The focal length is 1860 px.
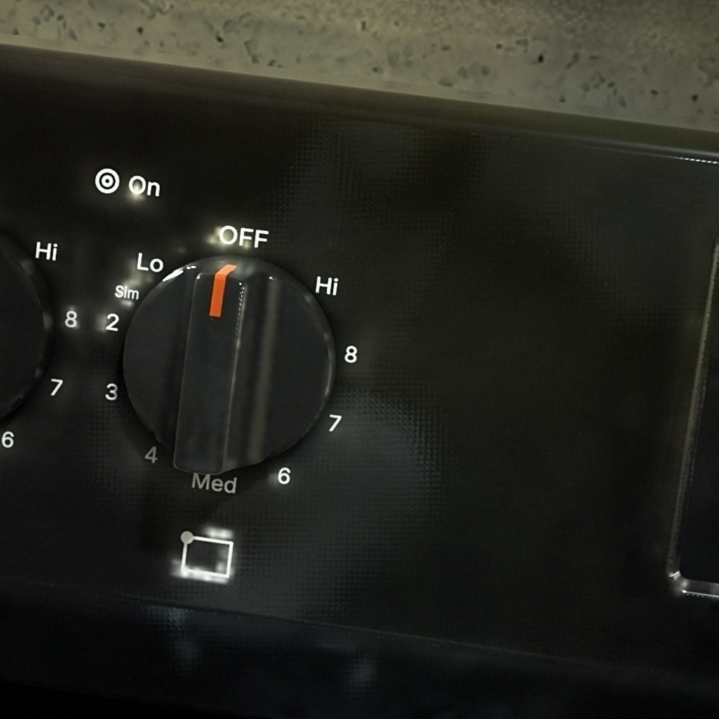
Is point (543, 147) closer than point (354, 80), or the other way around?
point (543, 147)

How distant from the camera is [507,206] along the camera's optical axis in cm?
46.7

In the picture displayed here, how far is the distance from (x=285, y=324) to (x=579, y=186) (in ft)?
0.266

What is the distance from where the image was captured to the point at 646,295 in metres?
0.466

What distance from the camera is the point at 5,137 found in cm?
47.6

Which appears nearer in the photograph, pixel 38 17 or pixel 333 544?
pixel 333 544

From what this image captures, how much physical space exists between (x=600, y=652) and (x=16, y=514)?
0.511 ft

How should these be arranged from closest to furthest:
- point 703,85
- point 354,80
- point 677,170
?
point 677,170, point 354,80, point 703,85

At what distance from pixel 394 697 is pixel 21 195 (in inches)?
6.48

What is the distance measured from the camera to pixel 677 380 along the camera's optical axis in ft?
1.533

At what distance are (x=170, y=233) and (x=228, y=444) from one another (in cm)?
6.2

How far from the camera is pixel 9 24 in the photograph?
583 mm

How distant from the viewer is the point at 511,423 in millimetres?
472

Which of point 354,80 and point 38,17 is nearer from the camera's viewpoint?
point 354,80

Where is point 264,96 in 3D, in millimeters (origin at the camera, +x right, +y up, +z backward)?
(-24, 67, -470)

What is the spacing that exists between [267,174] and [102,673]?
14.4 cm

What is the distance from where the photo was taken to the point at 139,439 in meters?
0.481

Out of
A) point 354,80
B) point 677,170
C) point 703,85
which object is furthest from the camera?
point 703,85

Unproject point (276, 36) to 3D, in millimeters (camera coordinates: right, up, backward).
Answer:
(-26, 100, -573)

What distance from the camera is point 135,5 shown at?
0.576 metres

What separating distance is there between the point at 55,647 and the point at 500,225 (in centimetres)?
16.5

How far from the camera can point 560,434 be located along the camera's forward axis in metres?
0.471

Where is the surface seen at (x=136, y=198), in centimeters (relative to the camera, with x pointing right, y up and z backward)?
(-5.7, 4.1, -47.5)
